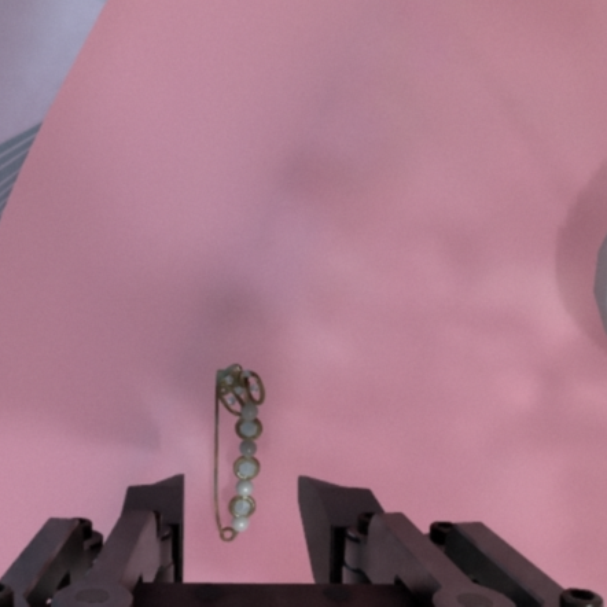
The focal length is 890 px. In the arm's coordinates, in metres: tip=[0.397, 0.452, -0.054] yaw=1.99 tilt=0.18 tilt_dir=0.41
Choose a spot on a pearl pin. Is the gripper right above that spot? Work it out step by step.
Pearl pin: pixel (239, 378)
Where the gripper would land: (236, 444)
Error right in the image: about 0.001 m
Error up in the image: about 0.024 m
Image right, in the arm's axes = (cos(yaw), sin(yaw)) = (cos(1.99), sin(1.99)) = (-0.407, 0.913)
Image up, in the arm's axes = (-sin(yaw), cos(yaw)) = (-0.913, -0.407)
Move = error right * image right + error up * image up = 0.001 * (-0.407, 0.913) + 0.024 * (-0.913, -0.407) = (-0.022, -0.009) m
Goal = tip + move = (0.397, 0.452) + (-0.022, -0.009) = (0.375, 0.443) m
Length of the move = sqrt((-0.022)^2 + (-0.009)^2) = 0.024 m
Lined up (within 0.02 m)? 0.024 >= 0.02, so no
